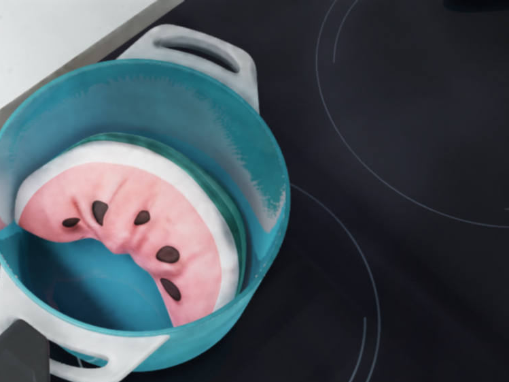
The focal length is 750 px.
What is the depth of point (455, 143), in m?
0.38
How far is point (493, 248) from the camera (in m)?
0.36
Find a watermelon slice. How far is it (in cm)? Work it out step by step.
Position in the image: (115, 210)
Endpoints: (53, 158), (242, 282)
Size in pixels = √((242 − 53)² + (282 − 158)²) = 226 px
Actual size ≈ 9.4 cm
Depth = focal length × actual size ÷ size in pixels = 750 × 9.4 ÷ 226 = 31.2 cm
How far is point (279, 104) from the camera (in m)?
0.39
